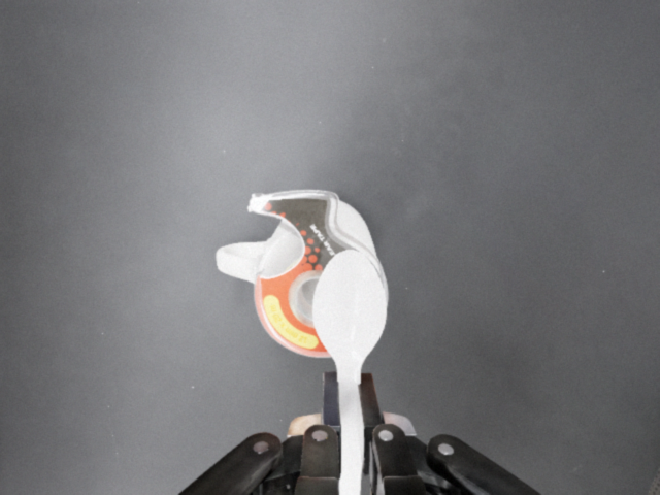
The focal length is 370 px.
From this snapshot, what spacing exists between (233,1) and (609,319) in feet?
1.410

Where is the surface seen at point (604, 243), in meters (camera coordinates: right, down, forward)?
(0.245, -0.003, 0.327)

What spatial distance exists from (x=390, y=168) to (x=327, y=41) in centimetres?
11.4

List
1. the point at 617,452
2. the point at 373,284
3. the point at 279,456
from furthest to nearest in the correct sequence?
the point at 617,452 > the point at 373,284 > the point at 279,456

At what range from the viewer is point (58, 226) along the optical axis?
0.325m

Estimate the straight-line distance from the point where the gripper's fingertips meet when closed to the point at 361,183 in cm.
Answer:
19.3

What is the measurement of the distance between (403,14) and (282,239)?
0.224 metres

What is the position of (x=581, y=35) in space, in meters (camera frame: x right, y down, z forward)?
(0.203, -0.171, 0.296)

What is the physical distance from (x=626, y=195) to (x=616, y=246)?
0.046 m

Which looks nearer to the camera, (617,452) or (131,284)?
(131,284)

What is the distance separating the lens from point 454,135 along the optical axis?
0.311 metres

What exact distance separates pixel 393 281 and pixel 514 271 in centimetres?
10.9

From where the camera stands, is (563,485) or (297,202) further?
(563,485)

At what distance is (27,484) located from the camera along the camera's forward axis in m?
0.373

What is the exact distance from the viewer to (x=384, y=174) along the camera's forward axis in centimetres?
31.7

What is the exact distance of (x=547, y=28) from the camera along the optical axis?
295mm

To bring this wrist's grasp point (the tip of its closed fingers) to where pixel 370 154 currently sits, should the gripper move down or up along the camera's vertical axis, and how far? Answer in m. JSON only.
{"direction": "up", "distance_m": 0.148}

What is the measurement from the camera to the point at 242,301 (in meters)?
0.338

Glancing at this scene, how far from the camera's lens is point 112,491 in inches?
14.75

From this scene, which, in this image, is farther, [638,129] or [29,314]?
[29,314]

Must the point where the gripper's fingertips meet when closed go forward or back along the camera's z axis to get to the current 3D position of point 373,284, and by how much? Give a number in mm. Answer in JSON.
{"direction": "back", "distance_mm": 18}

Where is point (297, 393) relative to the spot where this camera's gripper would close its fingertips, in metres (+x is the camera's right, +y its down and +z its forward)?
(-0.040, 0.073, 0.183)

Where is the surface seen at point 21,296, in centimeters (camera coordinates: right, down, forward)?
(-28.4, 4.5, 33.7)

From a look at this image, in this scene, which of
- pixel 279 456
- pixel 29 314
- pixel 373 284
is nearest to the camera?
pixel 279 456

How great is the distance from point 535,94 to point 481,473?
0.994 feet

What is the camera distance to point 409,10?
11.55 inches

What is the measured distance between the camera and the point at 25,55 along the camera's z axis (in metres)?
0.300
